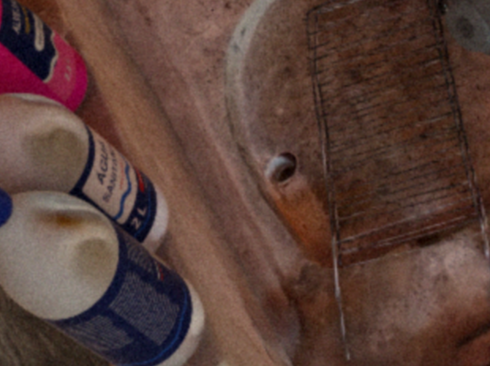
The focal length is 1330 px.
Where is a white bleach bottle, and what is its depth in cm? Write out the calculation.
Location: (139, 327)
Edge pixels: (53, 327), (126, 233)
Size in the image = √((126 − 53)² + (327 − 233)²) = 119 px
True size ≈ 9.9 cm
Depth = focal length × true size ÷ size in the image = 1330 × 9.9 ÷ 119 = 110.6 cm
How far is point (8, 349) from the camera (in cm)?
227.4
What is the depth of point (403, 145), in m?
1.517
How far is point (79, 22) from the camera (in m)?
1.558
